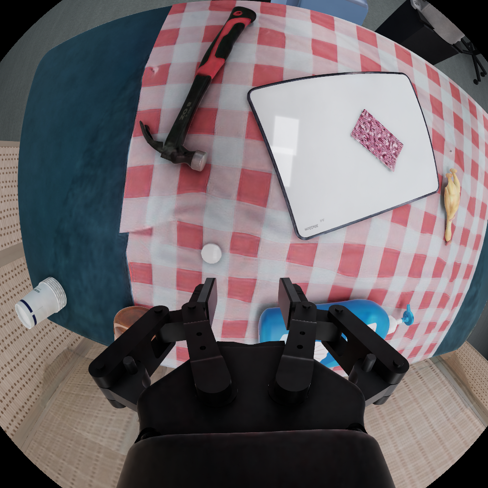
1. how far to the whiteboard located at <315, 173> from gripper tips in each direction
[cm]
right by 9.4 centimeters, up by 9.5 centimeters, forward by 14.2 centimeters
2. From the wrist camera, does the rectangular card located at <373, 135> show up left or right of the gripper?
right
3. With respect to the gripper, is the white round disc located at <209, 254> located on the left or on the right?
left
4. Say whether the arm needs to shift left or right to align with the yellow rubber chicken located at <452, 199>.
right
5. how far left-right is the spot at <163, 218> relative to the hand
[cm]
left by 11.9 centimeters
6. How far must the jaws travel forward to reach the level of the white round disc located at <209, 254>? [cm]
13.8 centimeters
